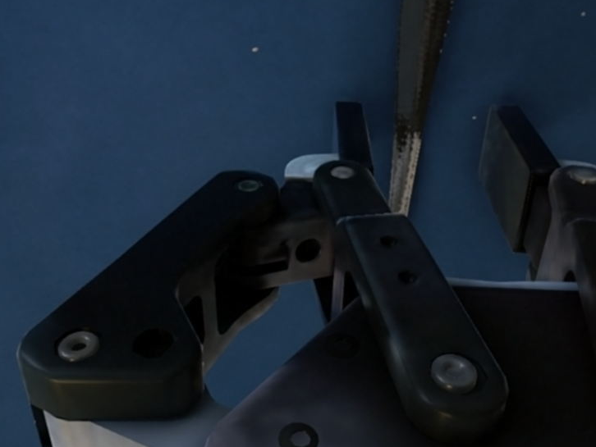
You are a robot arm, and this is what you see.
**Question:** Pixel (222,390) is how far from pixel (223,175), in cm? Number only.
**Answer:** 13.5

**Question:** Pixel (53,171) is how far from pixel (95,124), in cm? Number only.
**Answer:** 2.2

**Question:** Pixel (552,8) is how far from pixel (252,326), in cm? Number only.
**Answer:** 13.4

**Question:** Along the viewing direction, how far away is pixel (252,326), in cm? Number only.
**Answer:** 21.9

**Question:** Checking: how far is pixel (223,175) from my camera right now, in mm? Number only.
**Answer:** 122

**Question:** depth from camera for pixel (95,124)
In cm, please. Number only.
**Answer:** 17.9

